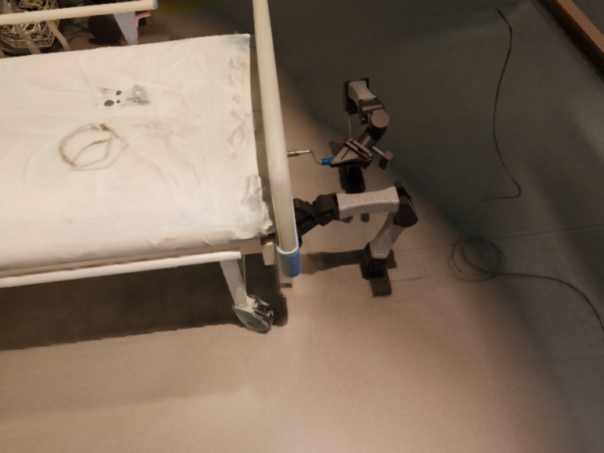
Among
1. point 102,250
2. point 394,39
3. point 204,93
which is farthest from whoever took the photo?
point 394,39

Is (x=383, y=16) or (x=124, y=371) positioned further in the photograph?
(x=383, y=16)

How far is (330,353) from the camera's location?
157.1 cm

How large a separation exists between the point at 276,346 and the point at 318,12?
215.6cm

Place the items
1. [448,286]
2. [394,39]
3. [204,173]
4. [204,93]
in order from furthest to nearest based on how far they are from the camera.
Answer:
[394,39] → [448,286] → [204,93] → [204,173]

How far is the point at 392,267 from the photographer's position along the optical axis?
175.9 centimetres

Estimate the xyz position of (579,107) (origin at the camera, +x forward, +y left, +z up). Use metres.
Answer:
(2.232, -1.342, 0.577)

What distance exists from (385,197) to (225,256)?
50.3cm

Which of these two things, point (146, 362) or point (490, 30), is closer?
point (146, 362)

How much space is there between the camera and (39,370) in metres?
1.587

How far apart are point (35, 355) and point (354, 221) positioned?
1.275 m

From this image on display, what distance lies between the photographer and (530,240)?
1798 millimetres

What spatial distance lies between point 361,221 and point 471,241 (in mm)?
437

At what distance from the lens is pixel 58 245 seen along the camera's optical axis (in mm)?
1126

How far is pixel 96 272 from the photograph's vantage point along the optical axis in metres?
1.196

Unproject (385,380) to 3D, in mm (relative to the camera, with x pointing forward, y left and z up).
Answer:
(1508, -274, -503)

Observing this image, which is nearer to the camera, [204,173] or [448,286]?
[204,173]

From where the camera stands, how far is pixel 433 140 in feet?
7.052

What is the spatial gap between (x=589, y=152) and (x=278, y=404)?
1.726 meters

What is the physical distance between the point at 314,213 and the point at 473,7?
216.5 cm

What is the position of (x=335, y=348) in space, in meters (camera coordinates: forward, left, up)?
(1.581, -0.115, -0.417)

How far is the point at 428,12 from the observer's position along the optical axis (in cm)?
279.4

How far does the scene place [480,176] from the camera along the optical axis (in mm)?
2004
